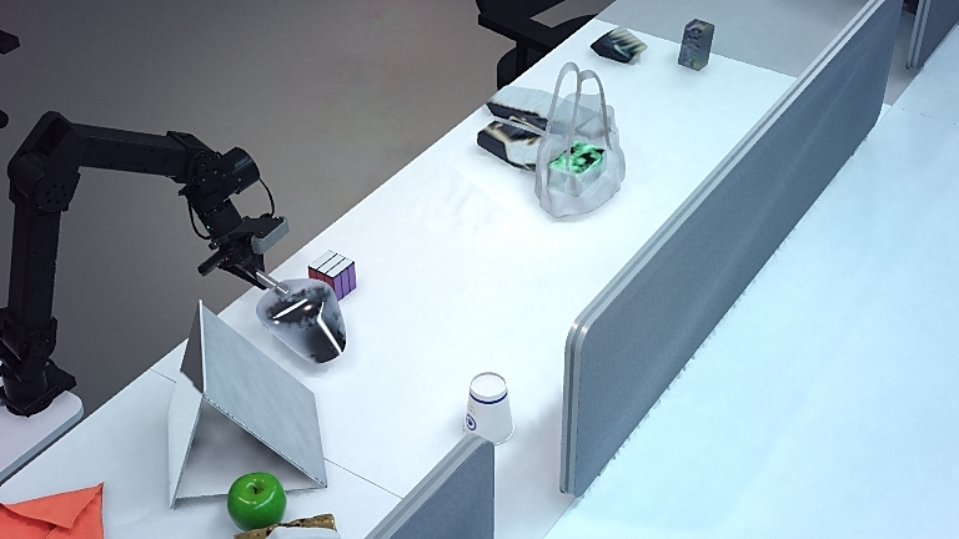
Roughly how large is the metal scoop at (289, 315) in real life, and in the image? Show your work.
Actual span ≈ 14.2 cm
Endpoints: (256, 309), (344, 327)
Span in the image = √((344 - 256)² + (327 - 309)²) = 90 px
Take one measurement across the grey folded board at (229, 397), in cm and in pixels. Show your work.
Actual span ≈ 20.2 cm
Endpoints: (169, 406), (306, 387)
Span in the image = √((306 - 169)² + (406 - 387)²) = 138 px
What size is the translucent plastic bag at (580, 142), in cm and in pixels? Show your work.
Actual span ≈ 24.9 cm
Endpoints: (580, 72), (580, 214)
Span in the image = 214 - 72 = 142 px
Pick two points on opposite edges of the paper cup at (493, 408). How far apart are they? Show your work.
Actual span ≈ 6.5 cm
Endpoints: (467, 404), (510, 411)
Span in the image = √((510 - 467)² + (411 - 404)²) = 44 px
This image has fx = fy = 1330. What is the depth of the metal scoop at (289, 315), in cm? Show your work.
Distance = focal length · actual span / span in the image = 1330 · 14.2 / 90 = 209.8 cm
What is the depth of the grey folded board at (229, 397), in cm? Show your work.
Distance = focal length · actual span / span in the image = 1330 · 20.2 / 138 = 194.7 cm
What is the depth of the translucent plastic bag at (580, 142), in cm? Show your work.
Distance = focal length · actual span / span in the image = 1330 · 24.9 / 142 = 233.2 cm
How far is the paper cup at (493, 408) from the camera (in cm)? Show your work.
Distance = focal length · actual span / span in the image = 1330 · 6.5 / 44 = 196.5 cm
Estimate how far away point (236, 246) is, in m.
2.074
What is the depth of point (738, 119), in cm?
264.1
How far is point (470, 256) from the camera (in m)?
2.297
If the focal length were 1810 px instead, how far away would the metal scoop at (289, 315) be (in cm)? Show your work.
Distance = focal length · actual span / span in the image = 1810 · 14.2 / 90 = 285.6 cm
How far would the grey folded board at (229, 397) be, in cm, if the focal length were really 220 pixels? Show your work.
Distance = focal length · actual span / span in the image = 220 · 20.2 / 138 = 32.2 cm
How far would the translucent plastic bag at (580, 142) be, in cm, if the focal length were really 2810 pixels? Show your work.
Distance = focal length · actual span / span in the image = 2810 · 24.9 / 142 = 492.7 cm
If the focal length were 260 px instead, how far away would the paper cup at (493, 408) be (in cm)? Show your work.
Distance = focal length · actual span / span in the image = 260 · 6.5 / 44 = 38.4 cm
